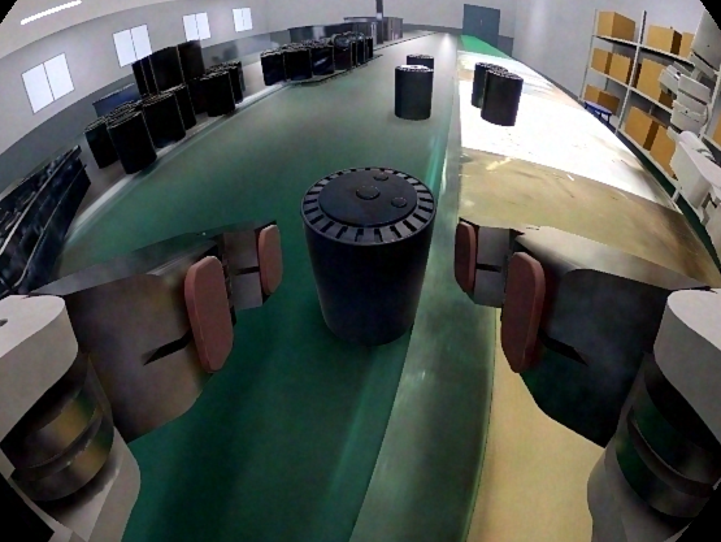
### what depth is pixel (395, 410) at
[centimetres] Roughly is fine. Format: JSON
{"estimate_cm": 13}

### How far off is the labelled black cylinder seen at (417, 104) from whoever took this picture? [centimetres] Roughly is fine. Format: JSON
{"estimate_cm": 39}

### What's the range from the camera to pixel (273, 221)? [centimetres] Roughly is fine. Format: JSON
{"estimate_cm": 14}

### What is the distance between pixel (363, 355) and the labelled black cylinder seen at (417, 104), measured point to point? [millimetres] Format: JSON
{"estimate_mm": 388}

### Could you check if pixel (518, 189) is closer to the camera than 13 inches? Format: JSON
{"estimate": true}

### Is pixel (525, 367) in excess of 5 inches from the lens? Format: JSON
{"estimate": false}

